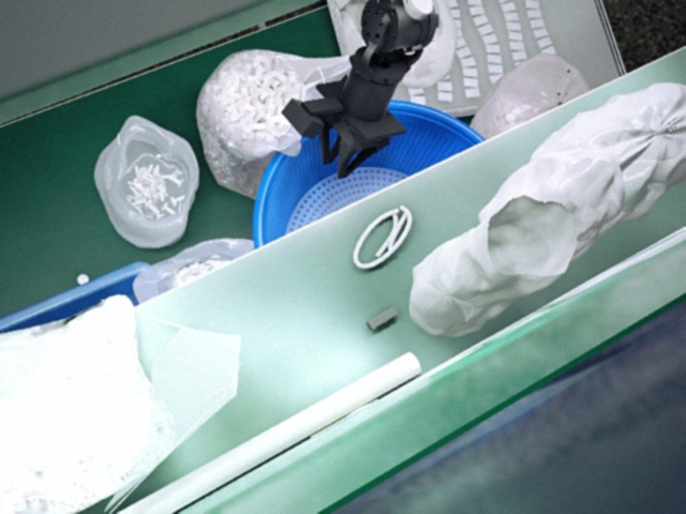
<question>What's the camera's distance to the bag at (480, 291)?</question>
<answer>94.3 cm</answer>
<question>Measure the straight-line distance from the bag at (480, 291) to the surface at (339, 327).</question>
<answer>19.4 cm</answer>
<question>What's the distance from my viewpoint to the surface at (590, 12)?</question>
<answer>172.6 cm</answer>
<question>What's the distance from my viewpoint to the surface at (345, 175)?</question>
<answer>123.2 cm</answer>
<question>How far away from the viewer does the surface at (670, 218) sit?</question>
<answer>122.1 cm</answer>
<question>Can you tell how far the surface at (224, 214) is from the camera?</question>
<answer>149.2 cm</answer>
